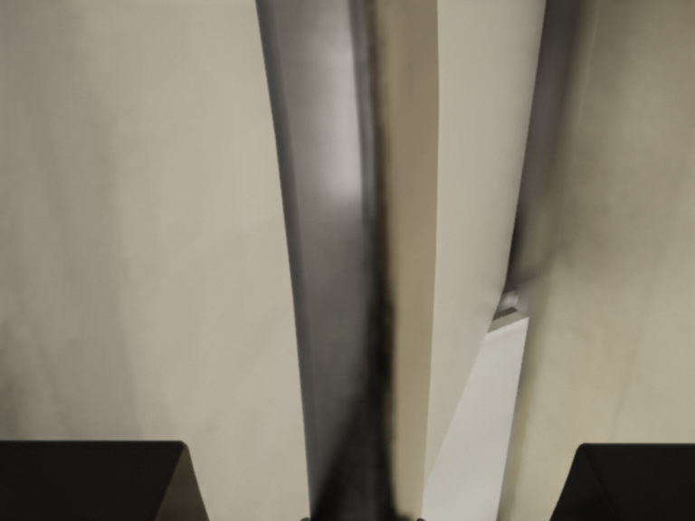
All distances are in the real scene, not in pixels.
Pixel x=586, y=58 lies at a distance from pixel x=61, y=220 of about 0.762m.
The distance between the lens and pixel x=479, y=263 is 0.592m.
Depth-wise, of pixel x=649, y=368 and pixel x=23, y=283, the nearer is pixel x=23, y=283.
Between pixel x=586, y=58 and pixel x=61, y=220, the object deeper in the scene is pixel x=586, y=58.
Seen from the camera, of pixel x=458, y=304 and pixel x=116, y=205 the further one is pixel x=458, y=304.
